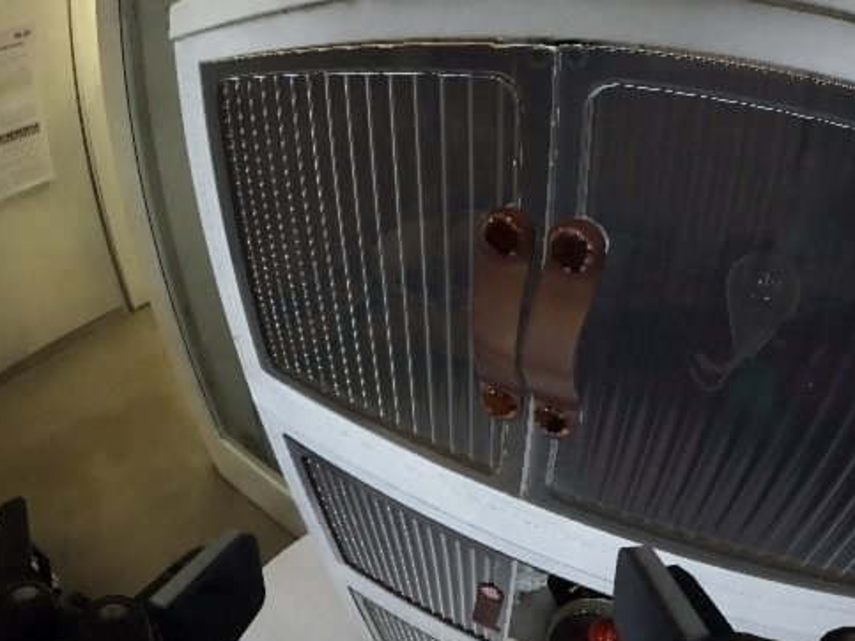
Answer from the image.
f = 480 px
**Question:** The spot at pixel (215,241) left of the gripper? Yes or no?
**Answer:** Yes.

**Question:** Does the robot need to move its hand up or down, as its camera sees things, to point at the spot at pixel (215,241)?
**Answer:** Up.

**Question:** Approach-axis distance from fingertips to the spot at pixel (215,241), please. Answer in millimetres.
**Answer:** 164 mm.

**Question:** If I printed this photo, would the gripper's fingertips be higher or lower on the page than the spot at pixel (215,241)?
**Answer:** Lower.

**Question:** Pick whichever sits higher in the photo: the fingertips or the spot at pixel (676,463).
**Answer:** The spot at pixel (676,463).

